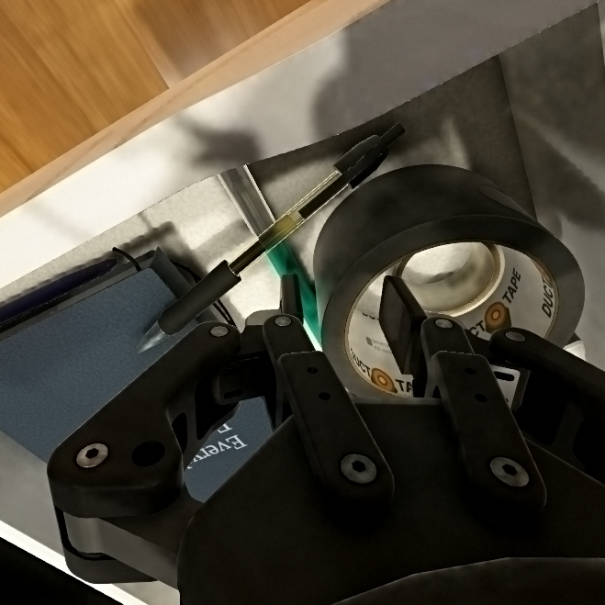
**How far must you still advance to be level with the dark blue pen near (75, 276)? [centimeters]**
2.7 cm.

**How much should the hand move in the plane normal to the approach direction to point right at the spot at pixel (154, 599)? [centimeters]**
10.5 cm to the left, 23.2 cm down.

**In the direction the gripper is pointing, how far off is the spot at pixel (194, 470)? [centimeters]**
3.0 cm.

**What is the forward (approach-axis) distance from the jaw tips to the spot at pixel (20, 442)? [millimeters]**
23 mm.

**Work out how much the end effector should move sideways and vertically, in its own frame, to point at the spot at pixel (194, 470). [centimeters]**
7.2 cm to the left, 12.7 cm down.

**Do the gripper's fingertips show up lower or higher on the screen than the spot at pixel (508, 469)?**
Higher.

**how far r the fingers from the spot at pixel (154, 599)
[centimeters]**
25.6 cm.

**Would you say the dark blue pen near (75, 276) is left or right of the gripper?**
Left.

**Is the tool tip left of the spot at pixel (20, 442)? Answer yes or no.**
No.

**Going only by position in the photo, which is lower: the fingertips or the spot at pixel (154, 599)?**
The spot at pixel (154, 599).

